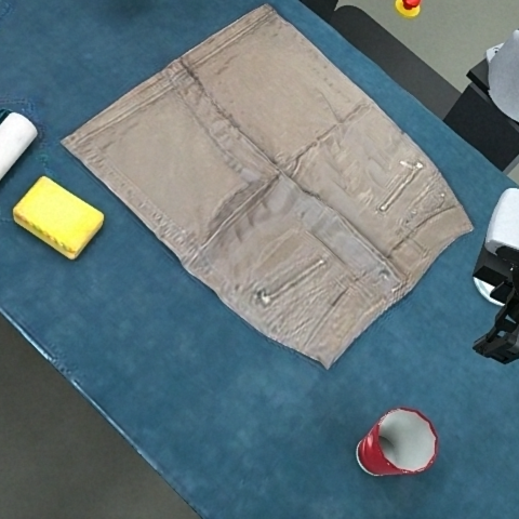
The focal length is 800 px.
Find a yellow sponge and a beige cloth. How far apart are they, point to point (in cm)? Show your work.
Yellow sponge: at (61, 229), depth ≈ 104.5 cm
Beige cloth: at (298, 190), depth ≈ 116.3 cm
Offset across the image ≈ 32.4 cm
Depth offset = 116.3 − 104.5 = 11.8 cm
Straight-line distance = √(offset across the image² + depth offset²) = √(32.4² + 11.8²) = 34.5 cm
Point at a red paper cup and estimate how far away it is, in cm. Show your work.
Position in the image: (399, 440)
Edge pixels: (394, 408), (399, 473)
Apparent span = √((399 − 394)² + (473 − 408)²) = 65 px
Physical span ≈ 7.7 cm
Distance from the camera = focal length × physical span / apparent span = 800 × 7.7 / 65 = 94.8 cm
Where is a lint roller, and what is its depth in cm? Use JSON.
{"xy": [11, 142], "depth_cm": 106.6}
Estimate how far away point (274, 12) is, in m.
1.306
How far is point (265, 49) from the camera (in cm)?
127.1
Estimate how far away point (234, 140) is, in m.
1.179
